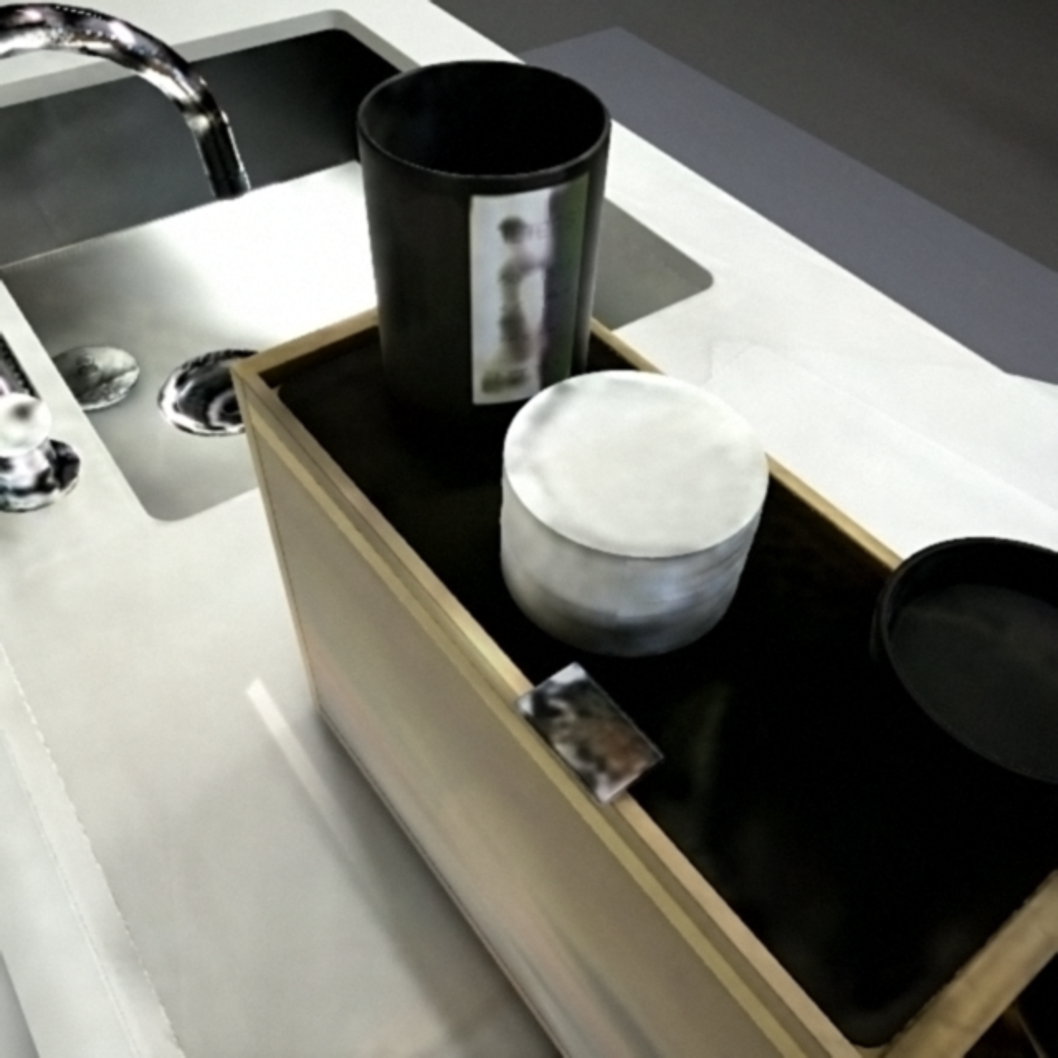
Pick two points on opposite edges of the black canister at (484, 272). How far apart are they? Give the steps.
Physical size ≈ 10.3 cm
Endpoints: (484, 59), (484, 432)
Apparent size = 432 - 59 = 373 px
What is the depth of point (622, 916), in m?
0.237
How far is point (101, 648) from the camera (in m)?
0.468
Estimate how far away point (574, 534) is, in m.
0.217
